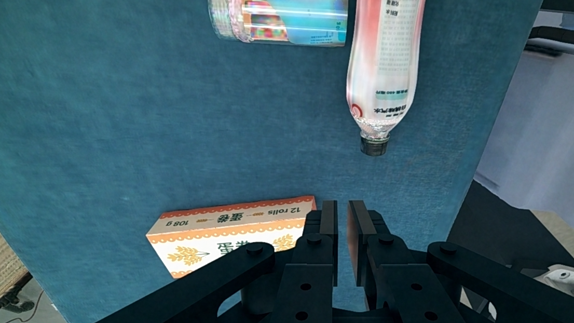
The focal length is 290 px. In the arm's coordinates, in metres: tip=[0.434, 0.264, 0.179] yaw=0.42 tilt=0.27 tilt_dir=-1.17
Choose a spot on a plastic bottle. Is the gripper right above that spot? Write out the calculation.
Plastic bottle: at (396, 51)
Going straight down, the gripper lands at: (333, 86)
Gap right in the picture ≈ 0.052 m
Gap up in the picture ≈ 0.047 m
Picture right, in the arm's axes = (cos(yaw), sin(yaw)) = (cos(0.42), sin(0.42)) = (0.913, 0.408)
Picture up, in the arm's axes = (-sin(yaw), cos(yaw)) = (-0.408, 0.913)
Move = gap right · picture right + gap up · picture up = 0.052 · (0.913, 0.408) + 0.047 · (-0.408, 0.913) = (0.028, 0.064) m
Target = tip + move = (0.434, 0.264) + (0.028, 0.064) = (0.462, 0.328) m
Length of the move = √(0.028² + 0.064²) = 0.070 m
Lined up (within 0.02 m)? 0.070 ≥ 0.02, so no
